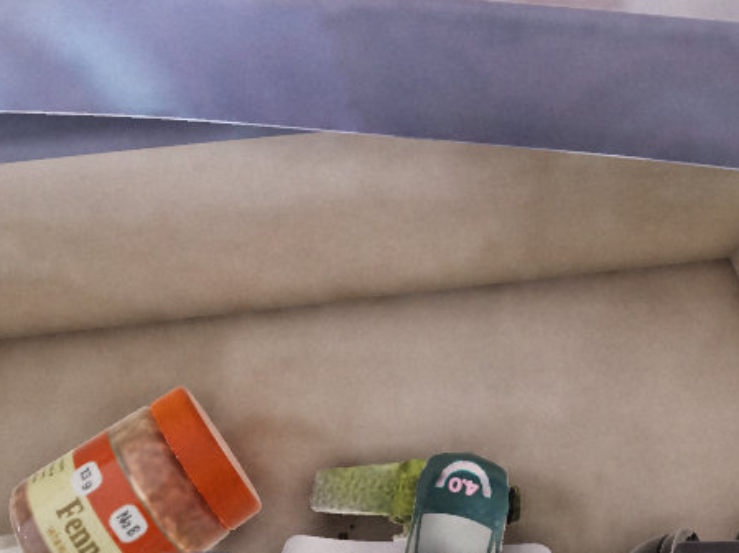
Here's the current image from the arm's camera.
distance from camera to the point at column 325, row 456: 20.4 centimeters
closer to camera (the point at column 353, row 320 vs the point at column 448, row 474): the point at column 448, row 474
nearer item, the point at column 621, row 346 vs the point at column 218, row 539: the point at column 218, row 539
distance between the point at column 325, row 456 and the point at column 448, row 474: 5.2 centimeters
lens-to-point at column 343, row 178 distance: 17.6 centimeters
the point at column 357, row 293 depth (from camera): 23.2 centimeters
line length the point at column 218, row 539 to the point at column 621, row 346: 15.2 centimeters
